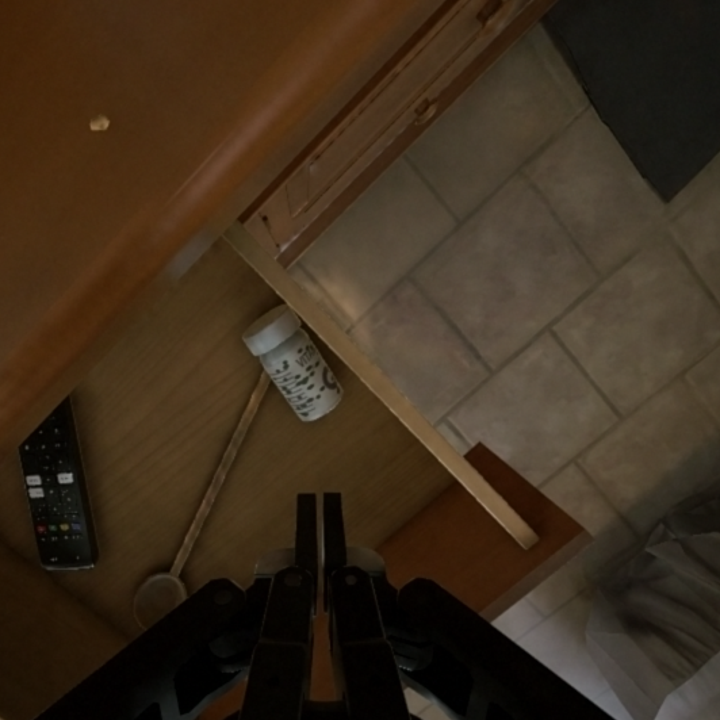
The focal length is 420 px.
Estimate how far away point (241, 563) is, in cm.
37.7
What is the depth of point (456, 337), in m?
0.966
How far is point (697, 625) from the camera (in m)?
0.929
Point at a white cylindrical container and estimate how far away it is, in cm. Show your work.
Position in the image: (306, 398)
Opposite edges: (280, 343), (328, 412)
Size in pixels = √((328 − 280)² + (412 − 343)²) = 84 px
Actual size ≈ 6.1 cm
Distance = focal length × actual size / size in pixels = 420 × 6.1 / 84 = 30.5 cm
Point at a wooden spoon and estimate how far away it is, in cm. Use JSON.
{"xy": [156, 588], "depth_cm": 37.6}
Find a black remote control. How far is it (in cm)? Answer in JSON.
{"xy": [50, 445], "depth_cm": 32.7}
